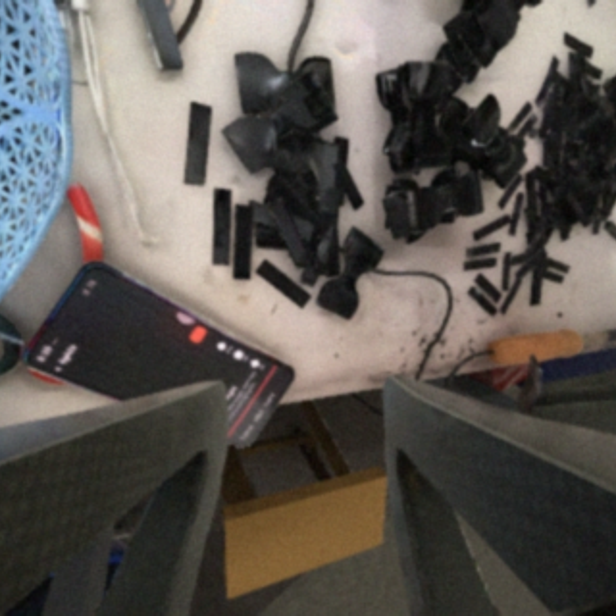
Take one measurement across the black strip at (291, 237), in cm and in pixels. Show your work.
Physical size ≈ 5.0 cm
Edge pixels: (275, 200), (305, 267)
Size in pixels = √((305 − 275)² + (267 − 200)²) = 73 px
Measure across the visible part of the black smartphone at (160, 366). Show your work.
Physical size ≈ 15.5 cm
Edge pixels: (54, 307), (263, 424)
Size in pixels = √((263 − 54)² + (424 − 307)²) = 240 px
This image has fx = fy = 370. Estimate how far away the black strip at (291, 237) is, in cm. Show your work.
Distance = focal length × physical size / size in pixels = 370 × 5.0 / 73 = 25.3 cm
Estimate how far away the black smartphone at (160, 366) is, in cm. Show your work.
Distance = focal length × physical size / size in pixels = 370 × 15.5 / 240 = 23.9 cm
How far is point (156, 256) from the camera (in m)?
0.234
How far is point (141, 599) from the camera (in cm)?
4.7
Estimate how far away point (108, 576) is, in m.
0.862
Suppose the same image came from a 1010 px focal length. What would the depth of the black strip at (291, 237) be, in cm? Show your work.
Distance = focal length × physical size / size in pixels = 1010 × 5.0 / 73 = 69.2 cm
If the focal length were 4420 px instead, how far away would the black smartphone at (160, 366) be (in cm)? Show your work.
Distance = focal length × physical size / size in pixels = 4420 × 15.5 / 240 = 285.5 cm
